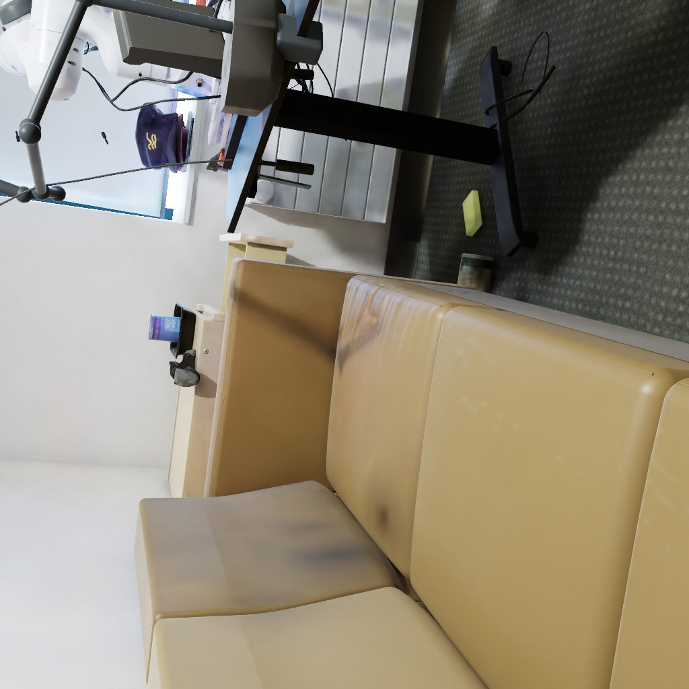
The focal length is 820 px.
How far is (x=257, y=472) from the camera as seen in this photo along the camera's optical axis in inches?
78.66

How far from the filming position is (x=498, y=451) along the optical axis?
1125 mm

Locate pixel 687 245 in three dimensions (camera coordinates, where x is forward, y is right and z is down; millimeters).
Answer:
(1475, 619, -178)

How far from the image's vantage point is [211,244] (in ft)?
8.37

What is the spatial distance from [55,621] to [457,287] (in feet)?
3.90

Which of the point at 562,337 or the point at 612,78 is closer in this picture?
the point at 562,337

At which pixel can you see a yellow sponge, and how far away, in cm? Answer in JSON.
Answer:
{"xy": [469, 209], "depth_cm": 232.6}

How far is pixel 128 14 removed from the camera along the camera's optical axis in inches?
58.66

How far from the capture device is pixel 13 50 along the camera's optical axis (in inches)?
69.55

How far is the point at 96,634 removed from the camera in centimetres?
155.4

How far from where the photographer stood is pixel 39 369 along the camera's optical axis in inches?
97.27

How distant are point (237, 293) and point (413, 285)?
1.363 feet

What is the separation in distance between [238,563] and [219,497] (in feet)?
1.32

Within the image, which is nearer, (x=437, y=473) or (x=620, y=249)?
(x=437, y=473)

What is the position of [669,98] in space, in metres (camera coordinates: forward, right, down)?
(1.565, 0.622, -0.471)

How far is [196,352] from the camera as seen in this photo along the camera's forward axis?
2.21 meters

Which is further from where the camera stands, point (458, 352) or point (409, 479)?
point (409, 479)

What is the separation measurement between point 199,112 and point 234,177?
0.74m

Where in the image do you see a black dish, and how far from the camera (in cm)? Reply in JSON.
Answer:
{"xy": [188, 320], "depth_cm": 226.4}
